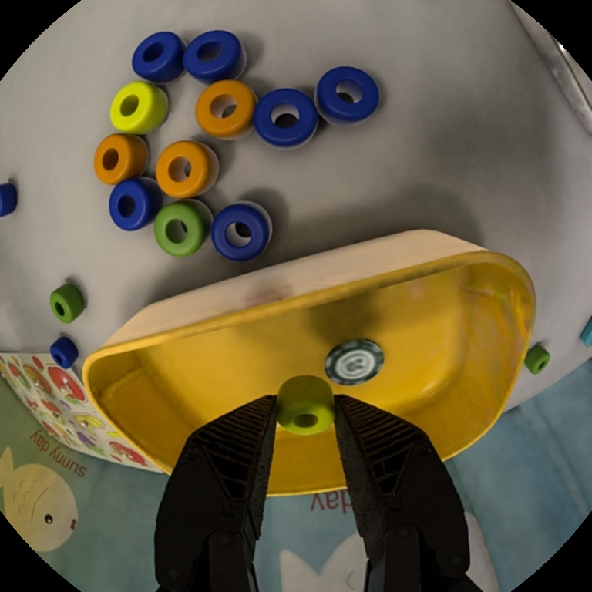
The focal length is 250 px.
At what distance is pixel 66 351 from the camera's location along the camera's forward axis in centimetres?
15.2

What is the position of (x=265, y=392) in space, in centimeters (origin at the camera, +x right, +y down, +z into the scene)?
(-2.3, 7.2, 17.7)

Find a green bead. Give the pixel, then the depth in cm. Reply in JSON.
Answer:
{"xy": [176, 236], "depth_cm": 11.5}

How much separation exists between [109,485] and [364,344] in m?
0.487

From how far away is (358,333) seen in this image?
153 mm

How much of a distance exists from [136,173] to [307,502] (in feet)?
1.099

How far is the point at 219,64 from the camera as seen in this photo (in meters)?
0.072

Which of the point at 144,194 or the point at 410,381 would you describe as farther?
the point at 410,381

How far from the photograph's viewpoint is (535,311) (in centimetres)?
7.9

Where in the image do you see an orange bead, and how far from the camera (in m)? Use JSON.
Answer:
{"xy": [200, 173], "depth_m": 0.095}

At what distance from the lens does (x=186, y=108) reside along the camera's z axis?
9.5cm

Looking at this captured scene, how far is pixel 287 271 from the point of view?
0.110m

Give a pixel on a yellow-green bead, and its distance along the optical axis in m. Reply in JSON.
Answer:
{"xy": [313, 393], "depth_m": 0.104}

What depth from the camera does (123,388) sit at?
0.136 metres

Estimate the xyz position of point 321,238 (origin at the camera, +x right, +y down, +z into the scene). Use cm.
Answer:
(1.3, -3.0, 12.9)

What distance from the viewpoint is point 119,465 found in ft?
0.992

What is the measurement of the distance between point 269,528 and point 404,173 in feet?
1.141

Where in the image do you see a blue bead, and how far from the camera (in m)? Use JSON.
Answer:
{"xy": [277, 102], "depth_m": 0.082}

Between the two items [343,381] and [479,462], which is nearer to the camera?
[343,381]

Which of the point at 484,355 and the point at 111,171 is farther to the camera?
the point at 484,355

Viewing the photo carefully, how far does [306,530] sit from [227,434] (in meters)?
0.235
